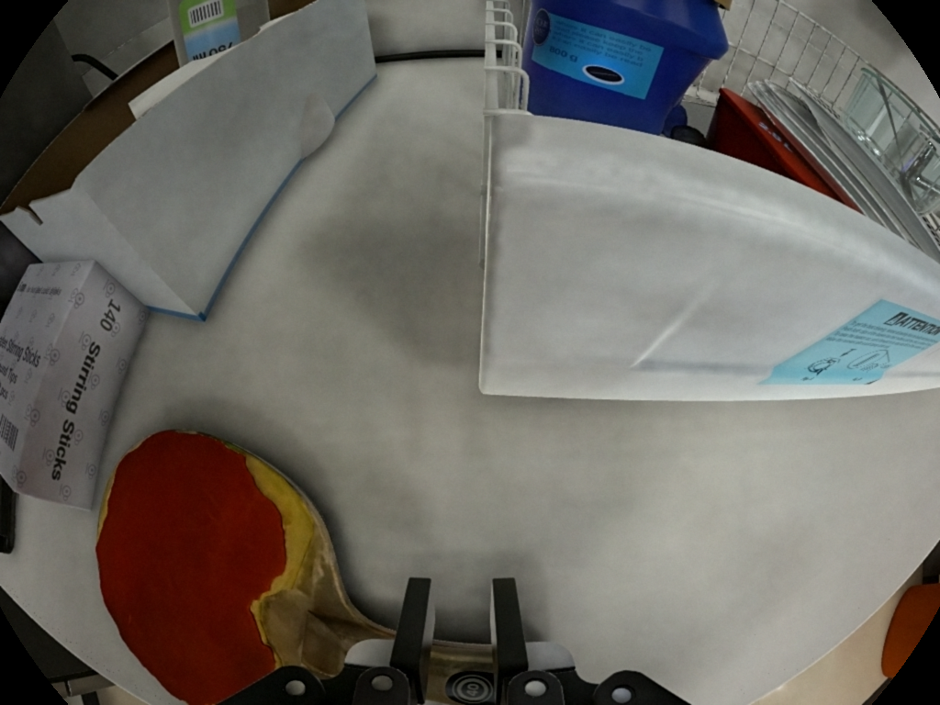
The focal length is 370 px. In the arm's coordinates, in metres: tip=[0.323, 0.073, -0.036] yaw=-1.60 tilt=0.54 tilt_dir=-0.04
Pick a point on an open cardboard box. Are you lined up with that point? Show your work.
Open cardboard box: at (166, 151)
Where the gripper would land: (463, 580)
Gap right in the image ≈ -0.141 m
Gap up in the image ≈ 0.163 m
Image right, in the arm's axes = (cos(yaw), sin(yaw)) = (cos(-1.60), sin(-1.60)) = (-0.029, -1.000)
Image up, in the arm's axes = (-sin(yaw), cos(yaw)) = (1.000, -0.029)
Move = gap right · image right + gap up · image up = -0.141 · (-0.029, -1.000) + 0.163 · (1.000, -0.029) = (0.167, 0.136) m
New position = tip + move = (0.323, 0.073) + (0.167, 0.136) = (0.490, 0.209) m
Length of the move = √(0.167² + 0.136²) = 0.215 m
Lined up (within 0.02 m)? 0.215 ≥ 0.02, so no
